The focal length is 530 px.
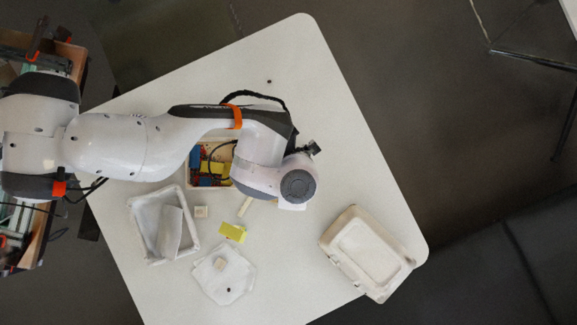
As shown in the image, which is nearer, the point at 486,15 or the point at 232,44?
the point at 232,44

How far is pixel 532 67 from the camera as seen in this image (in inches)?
87.90

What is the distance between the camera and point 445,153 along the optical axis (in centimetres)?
218.4

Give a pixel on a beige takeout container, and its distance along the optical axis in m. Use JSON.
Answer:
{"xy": [385, 272], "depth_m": 1.328}

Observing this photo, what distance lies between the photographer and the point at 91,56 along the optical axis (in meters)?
2.148

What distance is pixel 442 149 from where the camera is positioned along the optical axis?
7.169ft

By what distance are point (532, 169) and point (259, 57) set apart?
4.503ft

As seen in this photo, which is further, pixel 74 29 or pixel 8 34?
pixel 74 29

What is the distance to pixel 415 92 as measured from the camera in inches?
86.60

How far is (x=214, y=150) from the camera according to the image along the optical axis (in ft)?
3.951

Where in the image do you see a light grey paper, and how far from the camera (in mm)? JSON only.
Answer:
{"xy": [171, 217], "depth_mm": 1341}

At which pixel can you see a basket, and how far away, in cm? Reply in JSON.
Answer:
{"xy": [148, 217], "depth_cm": 138.1}

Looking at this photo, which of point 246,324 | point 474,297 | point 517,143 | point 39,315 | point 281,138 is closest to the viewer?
point 281,138

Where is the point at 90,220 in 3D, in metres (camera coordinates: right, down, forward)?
(-0.744, 0.216, 1.978)

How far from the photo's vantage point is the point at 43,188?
2.737ft

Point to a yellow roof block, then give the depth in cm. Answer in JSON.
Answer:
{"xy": [240, 235], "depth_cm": 122.3}

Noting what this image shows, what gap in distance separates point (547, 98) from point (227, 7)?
4.596 feet

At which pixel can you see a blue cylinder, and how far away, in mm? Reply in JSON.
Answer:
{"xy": [196, 150], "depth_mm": 1373}

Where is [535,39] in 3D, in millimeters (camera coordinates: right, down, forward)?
(1052, -524, 2243)

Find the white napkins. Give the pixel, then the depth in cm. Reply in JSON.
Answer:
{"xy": [209, 277], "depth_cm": 137.9}

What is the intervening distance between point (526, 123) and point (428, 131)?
419mm

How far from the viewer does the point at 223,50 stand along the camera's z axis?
1431 millimetres

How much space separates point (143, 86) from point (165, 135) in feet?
1.942
